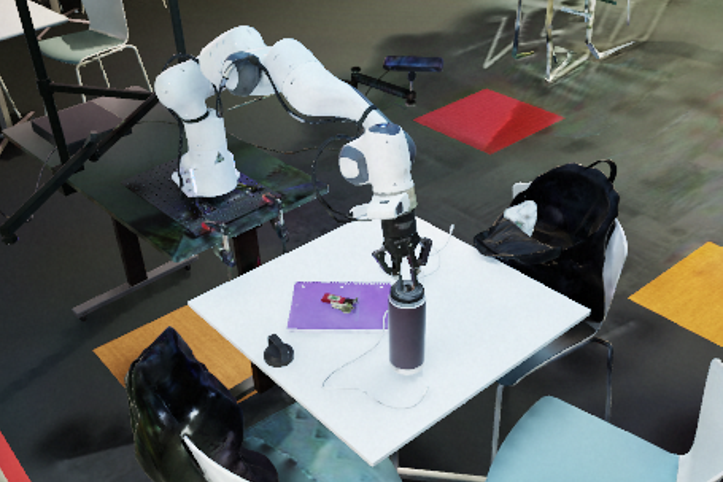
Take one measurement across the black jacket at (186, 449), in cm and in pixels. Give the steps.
Real size ≈ 24.2 cm
Edge pixels: (152, 480), (237, 404)
Size in pixels = sqrt((237 - 152)^2 + (480 - 404)^2) = 114 px
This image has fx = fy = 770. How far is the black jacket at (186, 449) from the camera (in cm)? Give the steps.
Distance = focal length * real size / size in pixels = 770 * 24.2 / 114 = 163.5 cm
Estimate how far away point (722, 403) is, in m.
1.716
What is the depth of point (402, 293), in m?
1.686
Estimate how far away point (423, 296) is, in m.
1.691
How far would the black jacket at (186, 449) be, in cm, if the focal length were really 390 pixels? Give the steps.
Distance = focal length * real size / size in pixels = 390 * 24.2 / 114 = 82.8 cm
